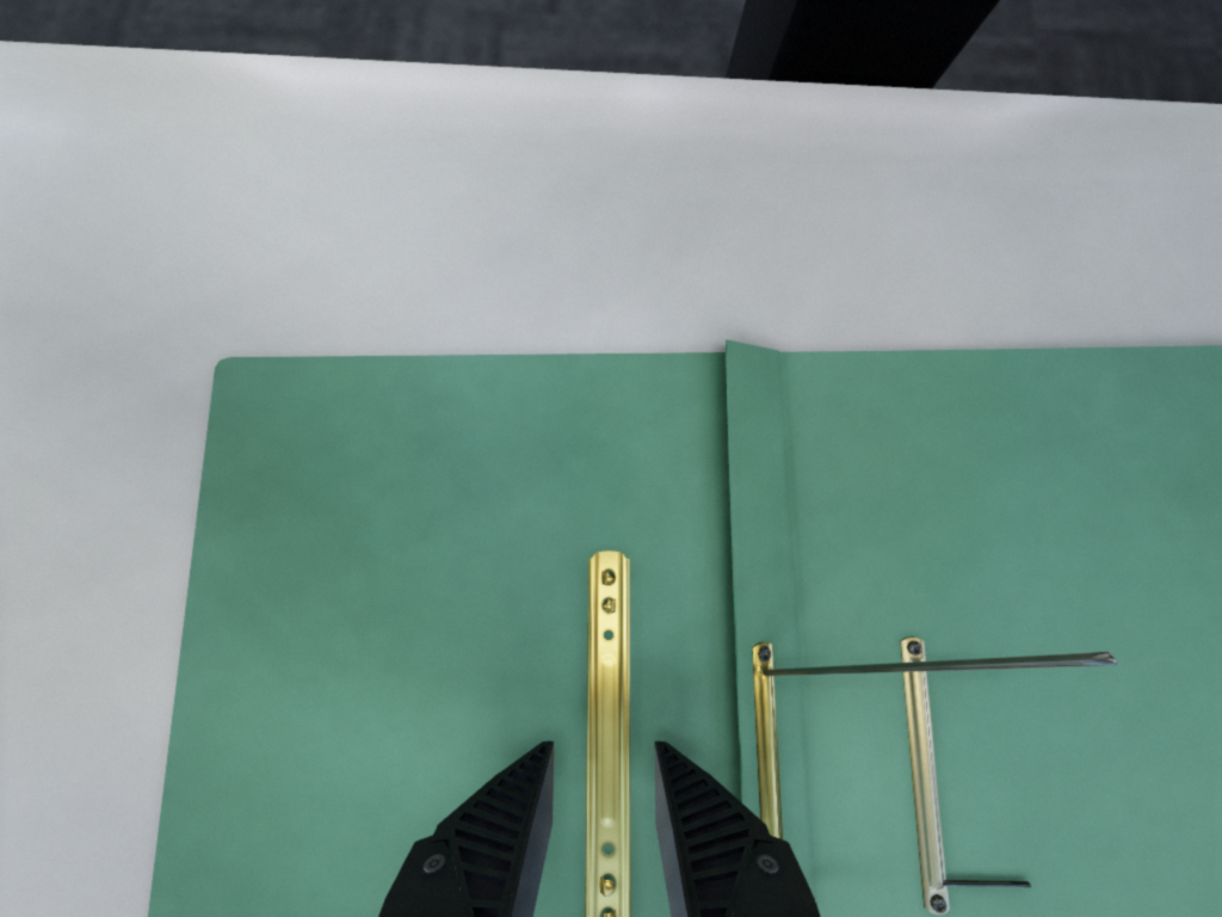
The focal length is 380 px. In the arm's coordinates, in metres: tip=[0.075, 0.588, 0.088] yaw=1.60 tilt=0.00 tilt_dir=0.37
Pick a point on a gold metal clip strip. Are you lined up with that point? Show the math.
Gold metal clip strip: at (606, 662)
Spot straight below the gripper: (604, 755)
Offset right in the image ≈ 0.000 m
Offset up in the image ≈ 0.035 m
Image right, in the arm's axes = (cos(yaw), sin(yaw)) = (cos(1.60), sin(1.60)) = (-0.029, 1.000)
Image up, in the arm's axes = (-sin(yaw), cos(yaw)) = (-1.000, -0.029)
Move = offset right · image right + offset up · image up = 0.000 · (-0.029, 1.000) + 0.035 · (-1.000, -0.029) = (-0.035, -0.001) m
Goal = tip + move = (0.075, 0.588) + (-0.035, -0.001) = (0.040, 0.587) m
Length of the move = √((-0.035)² + (-0.001)²) = 0.035 m
Lined up (within 0.02 m)? 0.035 ≥ 0.02, so no
